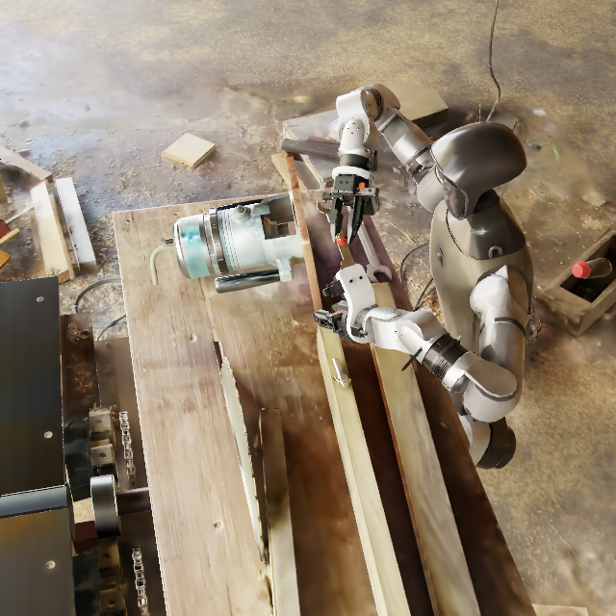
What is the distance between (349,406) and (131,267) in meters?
0.552

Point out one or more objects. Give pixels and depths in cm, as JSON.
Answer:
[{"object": "white offcut", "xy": [77, 232], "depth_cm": 311.0}]

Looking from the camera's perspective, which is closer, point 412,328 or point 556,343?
point 412,328

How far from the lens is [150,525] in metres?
1.556

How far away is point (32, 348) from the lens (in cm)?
170.1

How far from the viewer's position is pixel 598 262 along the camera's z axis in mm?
3010

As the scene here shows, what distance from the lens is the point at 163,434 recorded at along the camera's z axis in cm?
155.5

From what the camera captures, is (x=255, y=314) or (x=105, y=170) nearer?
(x=255, y=314)

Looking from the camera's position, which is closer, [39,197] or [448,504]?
[448,504]

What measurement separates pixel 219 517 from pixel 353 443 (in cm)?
22.9

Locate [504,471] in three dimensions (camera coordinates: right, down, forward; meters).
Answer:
(0.521, 0.431, 2.572)

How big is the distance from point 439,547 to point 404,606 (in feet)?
0.413

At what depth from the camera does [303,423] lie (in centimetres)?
157.9

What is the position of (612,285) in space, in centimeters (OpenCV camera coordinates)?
(92.8, -6.9, 296.4)

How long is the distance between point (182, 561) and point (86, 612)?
16.4cm

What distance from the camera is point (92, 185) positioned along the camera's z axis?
3360mm

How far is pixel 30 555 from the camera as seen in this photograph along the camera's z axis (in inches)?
55.61

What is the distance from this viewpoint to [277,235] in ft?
5.816
